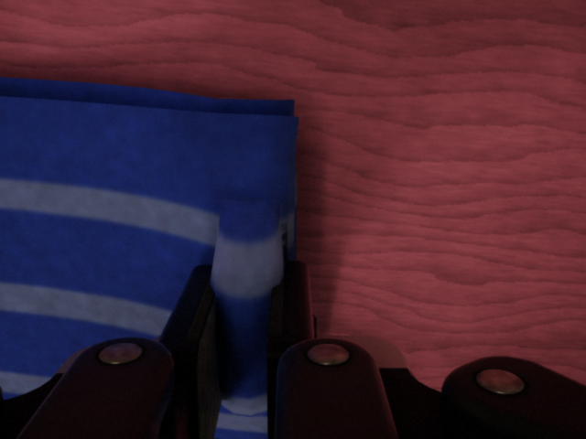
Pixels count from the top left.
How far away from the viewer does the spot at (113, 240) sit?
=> The spot at (113, 240) sits 12.0 cm from the camera.
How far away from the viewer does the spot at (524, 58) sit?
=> The spot at (524, 58) sits 12.0 cm from the camera.
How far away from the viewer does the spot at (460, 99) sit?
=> The spot at (460, 99) sits 12.3 cm from the camera.
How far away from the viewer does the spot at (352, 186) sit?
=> The spot at (352, 186) sits 13.2 cm from the camera.
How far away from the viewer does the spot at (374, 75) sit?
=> The spot at (374, 75) sits 12.1 cm from the camera.
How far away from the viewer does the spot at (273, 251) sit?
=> The spot at (273, 251) sits 9.8 cm from the camera.
